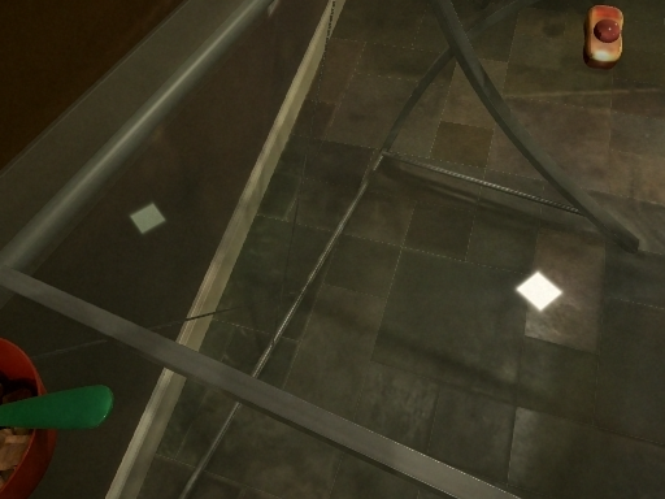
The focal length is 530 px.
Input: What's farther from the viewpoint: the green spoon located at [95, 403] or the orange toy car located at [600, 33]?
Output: The orange toy car.
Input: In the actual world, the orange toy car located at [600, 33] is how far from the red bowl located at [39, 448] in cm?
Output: 54.9 cm.
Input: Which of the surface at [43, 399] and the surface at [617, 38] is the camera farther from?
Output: The surface at [617, 38].
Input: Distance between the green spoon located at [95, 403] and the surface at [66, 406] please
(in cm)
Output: 1.9 cm.
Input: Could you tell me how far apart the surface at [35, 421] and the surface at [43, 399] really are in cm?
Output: 1.2 cm.
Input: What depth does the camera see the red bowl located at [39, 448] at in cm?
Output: 29.9 cm.
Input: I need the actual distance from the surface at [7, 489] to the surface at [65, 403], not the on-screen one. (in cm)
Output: 5.0 cm.
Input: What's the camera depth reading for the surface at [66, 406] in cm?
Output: 28.6 cm.
